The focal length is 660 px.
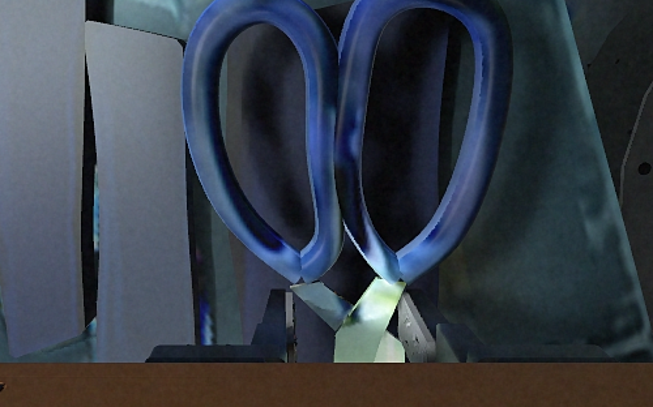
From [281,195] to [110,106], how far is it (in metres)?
0.062

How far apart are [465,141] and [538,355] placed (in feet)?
0.241

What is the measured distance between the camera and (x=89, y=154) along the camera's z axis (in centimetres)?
21.5

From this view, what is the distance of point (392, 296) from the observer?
19.7cm

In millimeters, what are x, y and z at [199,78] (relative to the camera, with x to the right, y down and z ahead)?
(-35, -34, 177)

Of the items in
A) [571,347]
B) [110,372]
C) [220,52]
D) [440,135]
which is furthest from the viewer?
[440,135]

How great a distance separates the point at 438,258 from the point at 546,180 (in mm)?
65

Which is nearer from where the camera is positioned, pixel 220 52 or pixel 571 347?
pixel 571 347

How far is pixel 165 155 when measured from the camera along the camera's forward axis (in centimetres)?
21.1

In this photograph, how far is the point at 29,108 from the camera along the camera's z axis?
205 mm

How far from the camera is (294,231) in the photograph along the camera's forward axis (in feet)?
0.726

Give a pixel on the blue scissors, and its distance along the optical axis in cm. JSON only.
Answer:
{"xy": [376, 1], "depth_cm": 17.6}

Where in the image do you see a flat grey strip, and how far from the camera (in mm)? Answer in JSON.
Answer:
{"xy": [50, 278], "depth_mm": 217}

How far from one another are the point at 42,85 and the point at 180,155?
0.049 meters

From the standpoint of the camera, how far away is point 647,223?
0.659 meters

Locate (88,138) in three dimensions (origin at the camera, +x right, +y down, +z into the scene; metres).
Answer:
(-0.078, -0.021, 0.212)

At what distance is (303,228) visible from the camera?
22.1 cm

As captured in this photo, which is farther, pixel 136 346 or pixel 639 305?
pixel 639 305

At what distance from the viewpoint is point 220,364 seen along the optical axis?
0.118 metres
